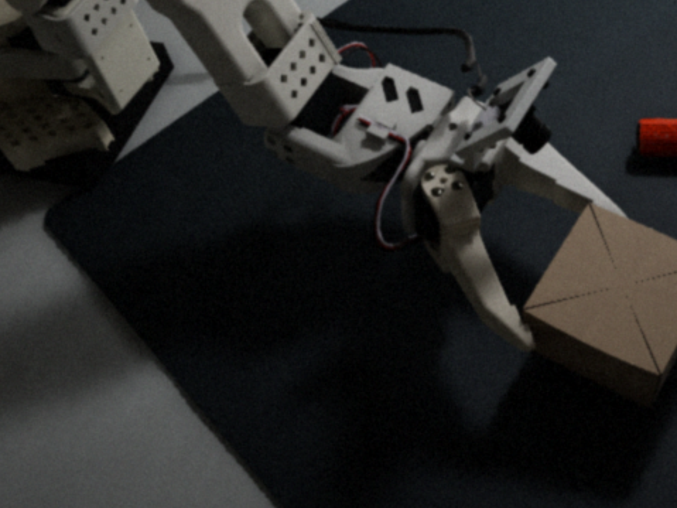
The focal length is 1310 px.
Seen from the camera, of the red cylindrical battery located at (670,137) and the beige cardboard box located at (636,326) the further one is the red cylindrical battery.
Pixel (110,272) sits 70.7 centimeters from the camera.
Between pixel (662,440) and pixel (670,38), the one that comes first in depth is pixel (662,440).
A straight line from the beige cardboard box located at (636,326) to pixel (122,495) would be 25.2 centimeters long.
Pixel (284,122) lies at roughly 61.5 centimeters from the camera.
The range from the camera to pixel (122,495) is 62.4 centimeters.
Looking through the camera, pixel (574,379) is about 59.9 centimeters away.
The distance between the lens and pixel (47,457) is 64.7 centimeters.
